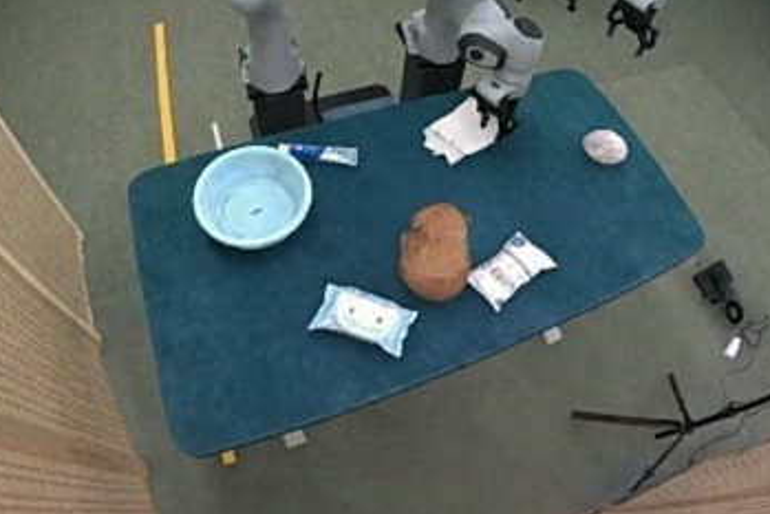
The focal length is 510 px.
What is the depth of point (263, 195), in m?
1.18
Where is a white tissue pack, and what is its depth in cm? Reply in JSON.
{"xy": [519, 250], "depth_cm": 110.2}
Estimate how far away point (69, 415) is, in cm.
105.4
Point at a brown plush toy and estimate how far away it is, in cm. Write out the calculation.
Pixel: (442, 230)
Edges: (433, 299), (437, 203)
Apparent span = sqrt((437 - 433)**2 + (299 - 203)**2) = 96 px
Physical span ~ 19.4 cm
Depth = focal length * physical span / apparent span = 510 * 19.4 / 96 = 103.1 cm
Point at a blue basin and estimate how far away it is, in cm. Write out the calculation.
Pixel: (243, 184)
Edges: (194, 197), (310, 197)
Apparent span = 310 - 194 = 116 px
Physical span ~ 25.8 cm
Depth = focal length * physical span / apparent span = 510 * 25.8 / 116 = 113.4 cm
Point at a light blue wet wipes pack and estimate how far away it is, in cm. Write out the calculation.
Pixel: (389, 316)
Edges: (322, 306), (405, 331)
Apparent span = sqrt((405 - 322)**2 + (331 - 306)**2) = 87 px
Physical span ~ 17.4 cm
Depth = focal length * physical span / apparent span = 510 * 17.4 / 87 = 102.0 cm
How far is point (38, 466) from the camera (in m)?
0.77
